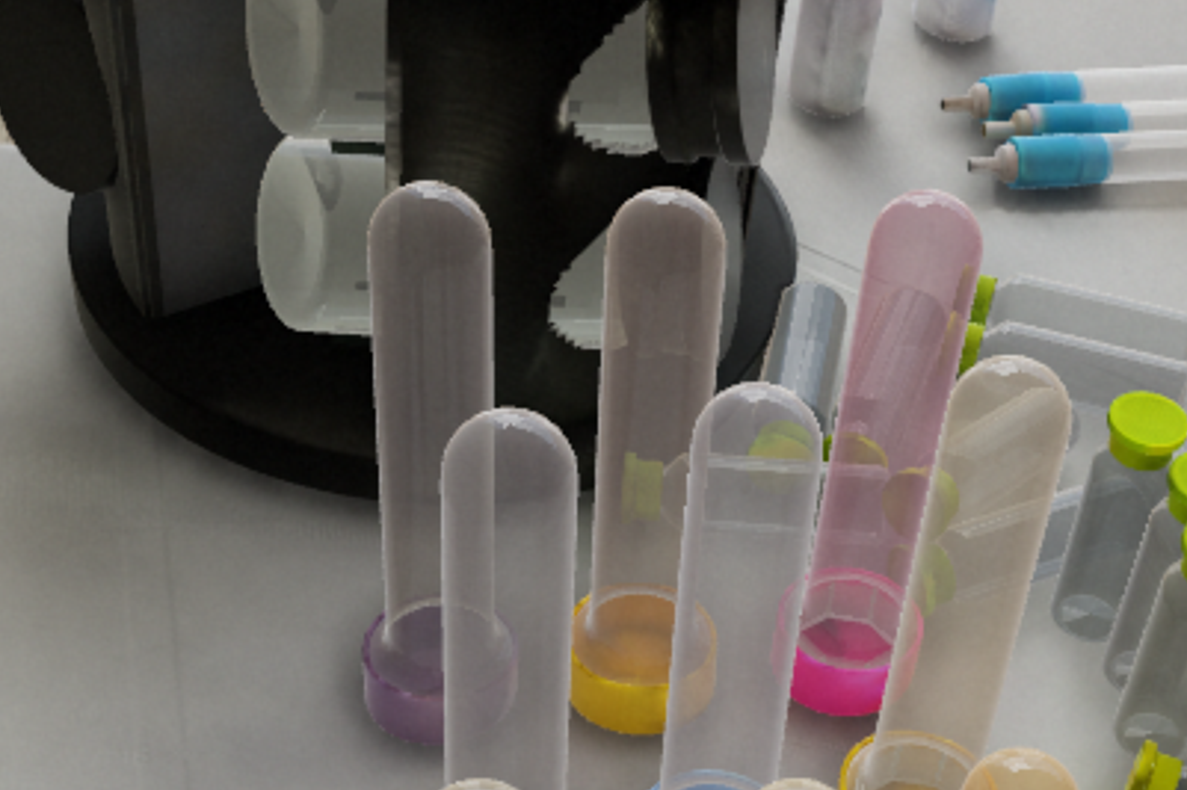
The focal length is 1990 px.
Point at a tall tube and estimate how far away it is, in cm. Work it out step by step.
Position in the image: (927, 687)
Edge pixels: (909, 585), (1020, 615)
Apparent size = sqrt((1020 - 909)^2 + (615 - 585)^2) = 115 px
Physical size ≈ 2.1 cm
Distance = focal length * physical size / apparent size = 1990 * 2.1 / 115 = 36.3 cm
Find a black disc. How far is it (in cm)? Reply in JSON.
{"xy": [28, 45], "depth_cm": 44.9}
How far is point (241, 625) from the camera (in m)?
0.44
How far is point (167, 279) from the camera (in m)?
0.47
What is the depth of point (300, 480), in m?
0.46
